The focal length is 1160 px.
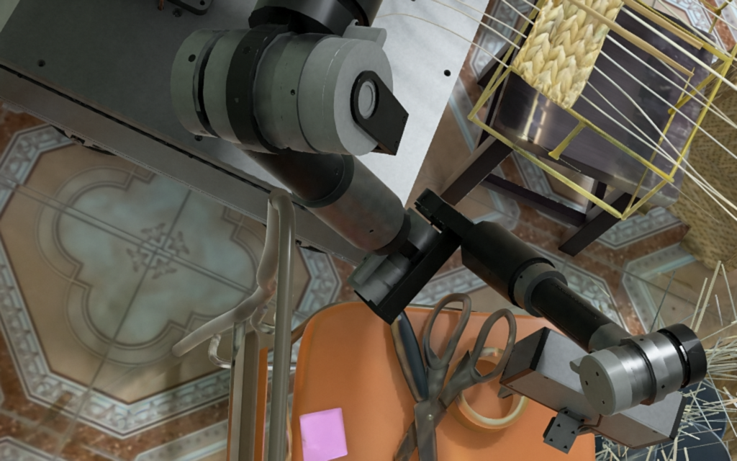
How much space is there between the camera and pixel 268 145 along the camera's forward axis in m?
0.87

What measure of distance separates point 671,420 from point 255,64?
52.4 centimetres

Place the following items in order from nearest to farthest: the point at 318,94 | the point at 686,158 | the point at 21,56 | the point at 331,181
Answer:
the point at 318,94
the point at 331,181
the point at 21,56
the point at 686,158

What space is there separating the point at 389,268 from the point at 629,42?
66.6 cm

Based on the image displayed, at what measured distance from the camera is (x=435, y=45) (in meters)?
1.55

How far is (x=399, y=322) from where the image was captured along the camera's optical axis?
1.31 m

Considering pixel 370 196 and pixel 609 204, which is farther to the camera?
pixel 609 204

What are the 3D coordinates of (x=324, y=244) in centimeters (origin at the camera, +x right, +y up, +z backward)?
(-5.9, -1.9, -153.4)

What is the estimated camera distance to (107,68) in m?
1.42

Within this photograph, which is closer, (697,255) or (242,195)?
(242,195)

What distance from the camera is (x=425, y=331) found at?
4.331 feet

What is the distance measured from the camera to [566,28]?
145.7cm

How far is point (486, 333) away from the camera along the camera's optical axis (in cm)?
130.6

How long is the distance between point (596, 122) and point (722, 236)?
0.50 meters

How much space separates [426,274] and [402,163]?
1.030ft

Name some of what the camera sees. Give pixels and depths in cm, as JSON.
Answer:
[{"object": "tape roll", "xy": [481, 426], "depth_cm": 128.3}, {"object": "scissors", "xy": [468, 365], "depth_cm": 129.3}, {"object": "black handled knife", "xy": [412, 372], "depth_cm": 128.9}, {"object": "reeds", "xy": [710, 367], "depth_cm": 149.9}]

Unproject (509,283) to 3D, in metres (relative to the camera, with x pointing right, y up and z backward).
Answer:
(0.129, -0.049, -1.067)

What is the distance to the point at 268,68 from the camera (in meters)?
0.84
